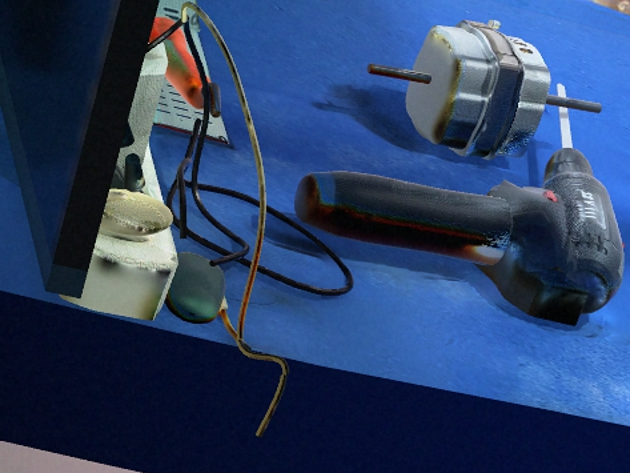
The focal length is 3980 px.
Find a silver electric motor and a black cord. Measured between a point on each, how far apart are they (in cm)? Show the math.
Silver electric motor: pixel (492, 73), depth ≈ 251.1 cm
Black cord: pixel (183, 208), depth ≈ 223.6 cm
Offset in the image plane ≈ 19.4 cm
Depth offset = 251.1 - 223.6 = 27.5 cm
Straight-line distance = sqrt(offset in the image plane^2 + depth offset^2) = sqrt(19.4^2 + 27.5^2) = 33.7 cm
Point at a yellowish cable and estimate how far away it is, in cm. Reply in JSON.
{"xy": [223, 47], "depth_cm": 220.5}
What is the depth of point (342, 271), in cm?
233.1
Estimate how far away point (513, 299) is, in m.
2.37
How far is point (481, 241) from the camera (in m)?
2.37
